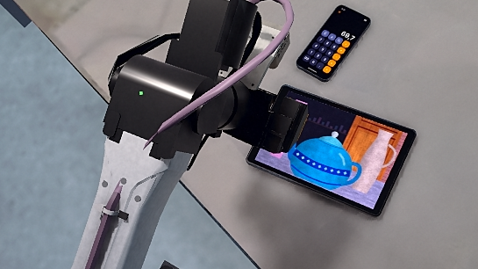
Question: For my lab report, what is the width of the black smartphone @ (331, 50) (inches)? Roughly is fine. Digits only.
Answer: 3

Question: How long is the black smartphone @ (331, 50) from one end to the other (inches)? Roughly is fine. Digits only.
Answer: 6

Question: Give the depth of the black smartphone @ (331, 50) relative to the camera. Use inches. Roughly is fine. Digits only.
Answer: 35

